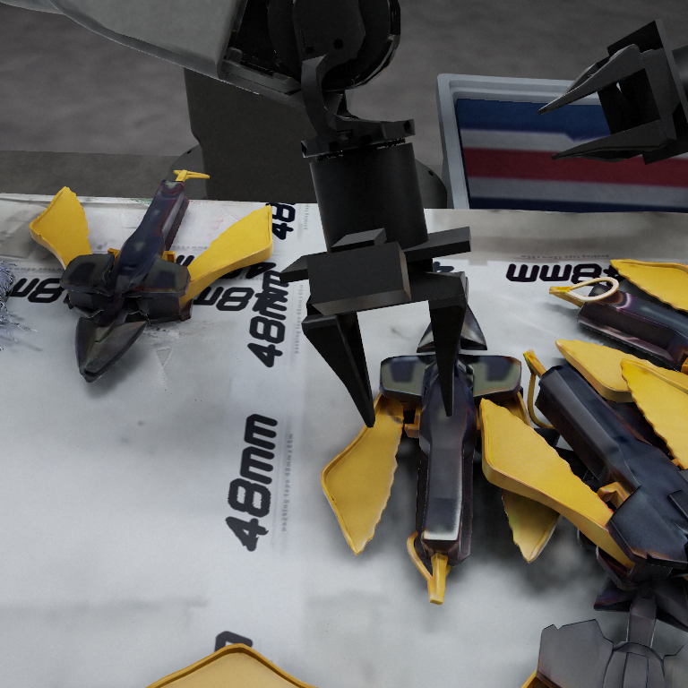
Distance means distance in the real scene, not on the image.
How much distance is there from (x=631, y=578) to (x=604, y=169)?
1352 millimetres

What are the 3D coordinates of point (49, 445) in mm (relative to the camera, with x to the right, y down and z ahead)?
(-200, 69, 565)

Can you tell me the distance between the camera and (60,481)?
1.791ft

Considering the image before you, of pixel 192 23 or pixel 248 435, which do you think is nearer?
pixel 192 23

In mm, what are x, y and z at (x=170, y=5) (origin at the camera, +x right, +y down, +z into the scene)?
(-89, -173, 426)

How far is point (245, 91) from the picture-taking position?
944 millimetres

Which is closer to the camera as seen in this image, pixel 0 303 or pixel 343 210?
pixel 343 210

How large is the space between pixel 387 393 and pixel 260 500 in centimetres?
11.1

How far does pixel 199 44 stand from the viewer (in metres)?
0.429

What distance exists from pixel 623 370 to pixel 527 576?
0.521 feet

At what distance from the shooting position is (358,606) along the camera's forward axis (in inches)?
19.43

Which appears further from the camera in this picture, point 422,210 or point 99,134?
point 99,134

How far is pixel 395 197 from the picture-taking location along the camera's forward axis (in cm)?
43.4

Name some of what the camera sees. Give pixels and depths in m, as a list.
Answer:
- toy (636,465): 0.484 m

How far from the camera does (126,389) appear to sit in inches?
23.67

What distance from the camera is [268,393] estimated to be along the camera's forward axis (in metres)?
0.602

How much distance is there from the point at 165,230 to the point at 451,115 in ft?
2.992

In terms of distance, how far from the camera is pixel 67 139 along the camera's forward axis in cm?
209.9
